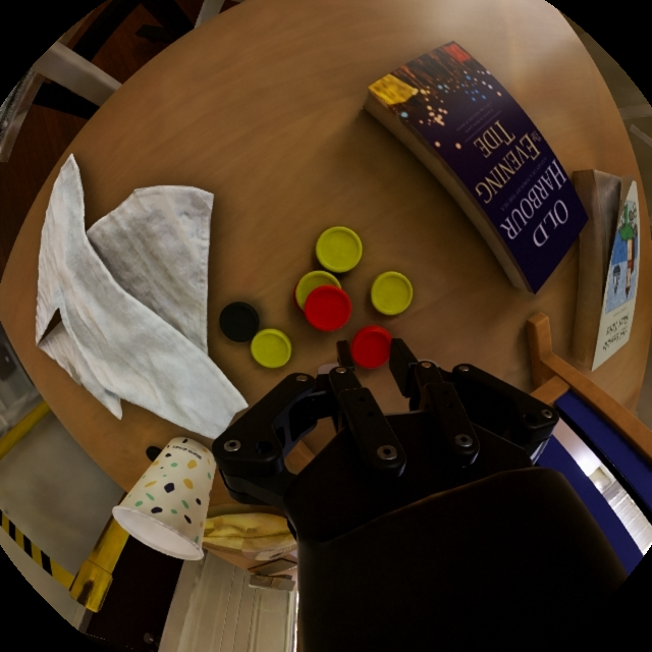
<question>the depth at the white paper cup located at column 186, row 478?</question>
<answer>~19.7 centimeters</answer>
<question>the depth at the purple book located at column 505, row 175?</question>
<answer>~13.6 centimeters</answer>
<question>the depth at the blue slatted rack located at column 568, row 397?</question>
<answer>~15.3 centimeters</answer>
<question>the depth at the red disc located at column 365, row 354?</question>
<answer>~19.9 centimeters</answer>
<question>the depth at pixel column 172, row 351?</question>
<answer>~19.1 centimeters</answer>
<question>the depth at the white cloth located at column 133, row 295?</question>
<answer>~18.5 centimeters</answer>
